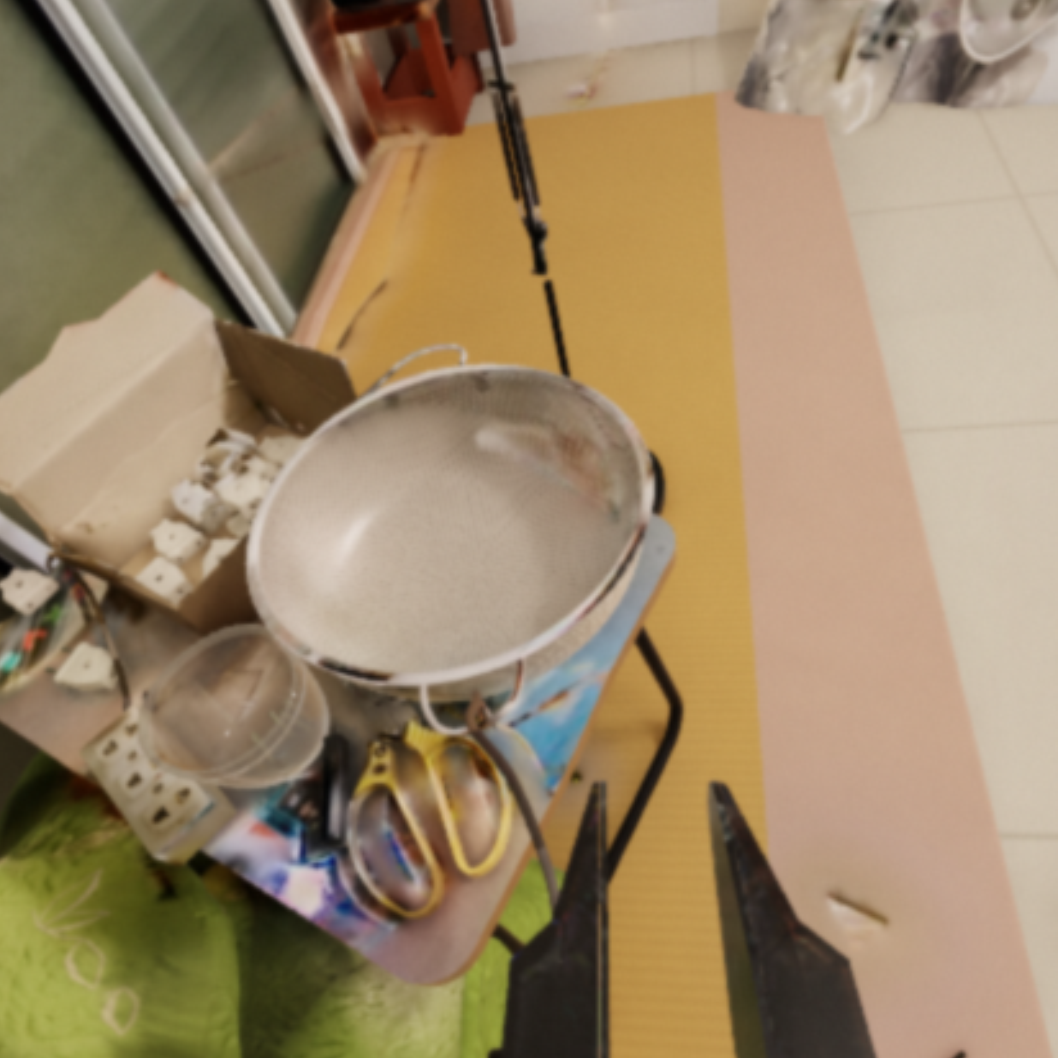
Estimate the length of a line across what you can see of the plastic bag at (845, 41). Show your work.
True span ≈ 34.5 cm
Opposite edges: (765, 12), (906, 63)
Span in the image = √((906 − 765)² + (63 − 12)²) = 150 px
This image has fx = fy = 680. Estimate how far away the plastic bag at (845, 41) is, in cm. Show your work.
Distance = focal length × true span ÷ span in the image = 680 × 34.5 ÷ 150 = 156.4 cm
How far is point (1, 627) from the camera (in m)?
0.596
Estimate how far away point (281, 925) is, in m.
0.447
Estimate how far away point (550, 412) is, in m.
0.556
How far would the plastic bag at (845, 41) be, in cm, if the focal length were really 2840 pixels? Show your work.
Distance = focal length × true span ÷ span in the image = 2840 × 34.5 ÷ 150 = 653.2 cm
